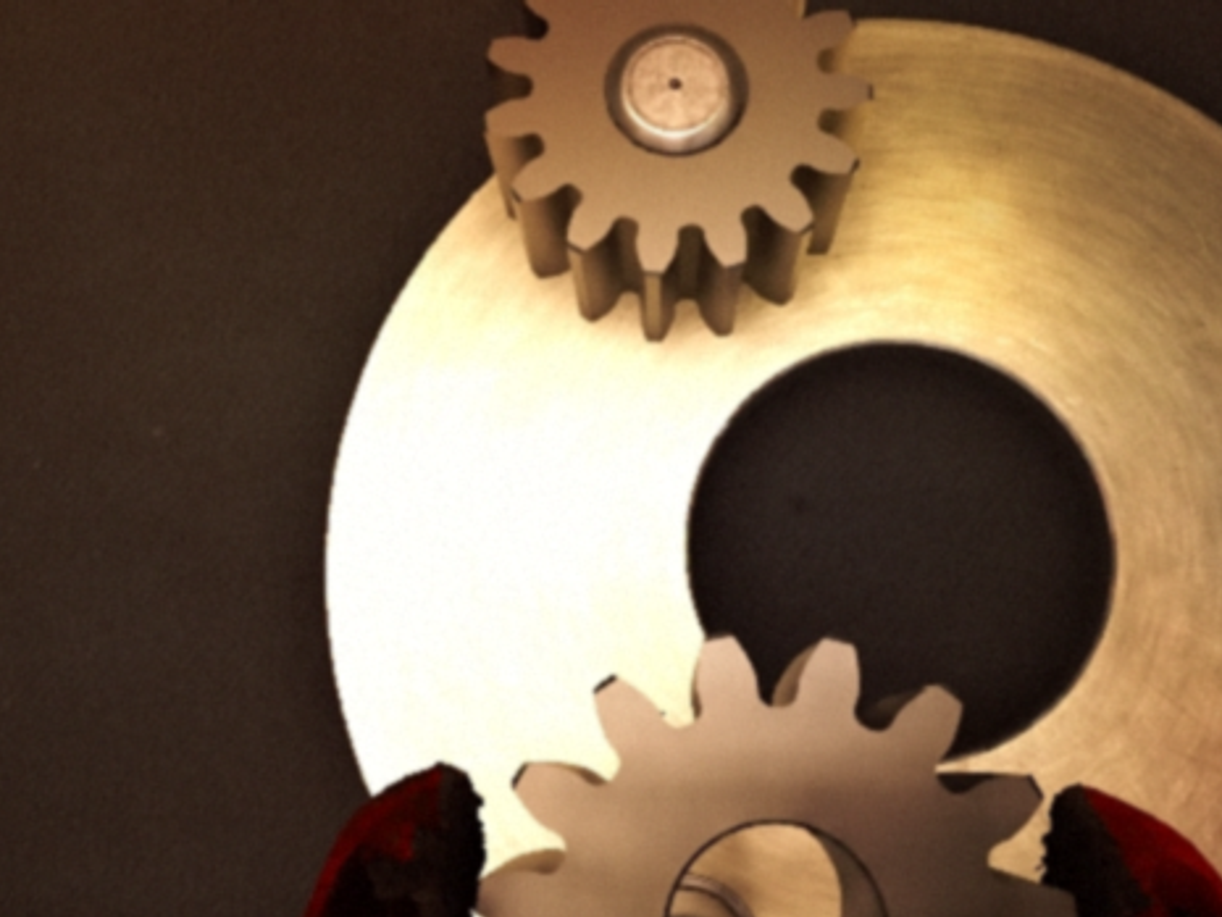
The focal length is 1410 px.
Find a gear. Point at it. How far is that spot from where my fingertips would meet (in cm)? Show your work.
Where the fingertips would meet: at (761, 842), depth ≈ 11.2 cm
Gear: at (931, 868), depth ≈ 9.8 cm
Forward = object depth - fingertip depth = 9.8 - 11.2 = -1.4 cm
Right of the fingertips ≈ 1.1 cm
Down from the fingertips ≈ -0.2 cm
Distance = √(forward² + right² + down²) = √((-1.4)² + 1.1² + (-0.2)²) = 1.8 cm
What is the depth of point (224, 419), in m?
0.180
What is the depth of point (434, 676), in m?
0.166
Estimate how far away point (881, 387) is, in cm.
18.1
